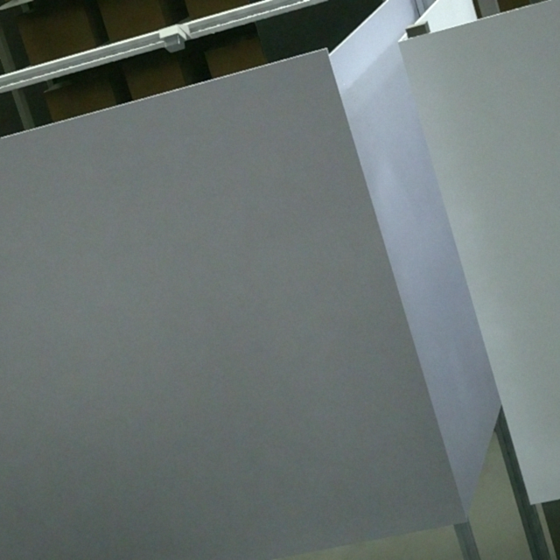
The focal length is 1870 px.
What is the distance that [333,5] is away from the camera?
4897 millimetres

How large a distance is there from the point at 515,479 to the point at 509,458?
5.8 cm

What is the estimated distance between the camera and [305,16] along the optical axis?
193.74 inches

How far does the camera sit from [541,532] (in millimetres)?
4728

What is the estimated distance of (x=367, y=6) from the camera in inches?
192.05

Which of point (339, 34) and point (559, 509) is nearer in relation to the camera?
point (559, 509)

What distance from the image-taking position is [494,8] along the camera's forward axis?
181.42 inches

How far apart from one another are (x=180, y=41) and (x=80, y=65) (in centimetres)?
31.0

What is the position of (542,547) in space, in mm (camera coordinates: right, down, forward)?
(665, 678, 4732)

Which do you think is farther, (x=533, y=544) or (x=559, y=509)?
(x=533, y=544)

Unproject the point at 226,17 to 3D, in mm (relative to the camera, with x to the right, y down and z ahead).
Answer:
(-137, -672, 4767)

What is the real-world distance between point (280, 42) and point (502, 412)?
1151 mm

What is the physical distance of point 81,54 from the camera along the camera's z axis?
488.1 cm

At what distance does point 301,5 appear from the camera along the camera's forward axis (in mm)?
4716

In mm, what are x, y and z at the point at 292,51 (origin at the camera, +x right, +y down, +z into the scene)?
(34, -608, 4956)

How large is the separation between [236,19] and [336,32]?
29.6 centimetres

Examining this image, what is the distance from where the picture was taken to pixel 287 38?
4.95m

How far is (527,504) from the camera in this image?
470.8 centimetres

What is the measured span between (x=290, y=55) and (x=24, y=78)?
2.323ft

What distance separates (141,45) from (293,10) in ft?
1.36

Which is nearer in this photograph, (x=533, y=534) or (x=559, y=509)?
(x=559, y=509)
